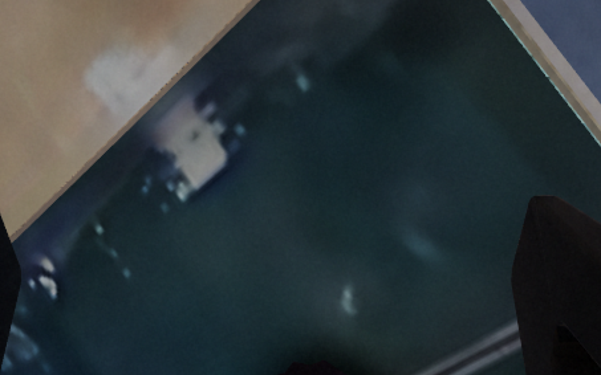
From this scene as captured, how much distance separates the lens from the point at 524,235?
0.08m

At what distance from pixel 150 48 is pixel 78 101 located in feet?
0.09

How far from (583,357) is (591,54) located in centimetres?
85.0

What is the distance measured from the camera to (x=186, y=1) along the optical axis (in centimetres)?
15.5

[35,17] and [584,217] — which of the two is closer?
[584,217]

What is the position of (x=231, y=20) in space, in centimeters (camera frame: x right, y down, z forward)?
(-1.6, -3.8, 15.1)

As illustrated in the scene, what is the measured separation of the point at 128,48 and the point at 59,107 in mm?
28

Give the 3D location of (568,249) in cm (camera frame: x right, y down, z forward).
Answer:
(2.6, 0.6, 6.6)

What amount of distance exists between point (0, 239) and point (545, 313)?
63mm

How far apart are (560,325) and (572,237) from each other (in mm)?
10

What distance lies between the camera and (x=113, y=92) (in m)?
0.17

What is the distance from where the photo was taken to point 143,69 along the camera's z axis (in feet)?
0.54

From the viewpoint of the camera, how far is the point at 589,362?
0.07 m

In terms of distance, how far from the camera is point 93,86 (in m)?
0.17

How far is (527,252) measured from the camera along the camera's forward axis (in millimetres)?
79

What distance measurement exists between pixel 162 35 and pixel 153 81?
0.038 feet

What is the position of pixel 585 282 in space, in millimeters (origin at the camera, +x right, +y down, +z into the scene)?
(26, 9, 62)

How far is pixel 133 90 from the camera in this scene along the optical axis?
16.7cm

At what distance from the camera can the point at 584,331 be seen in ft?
0.21
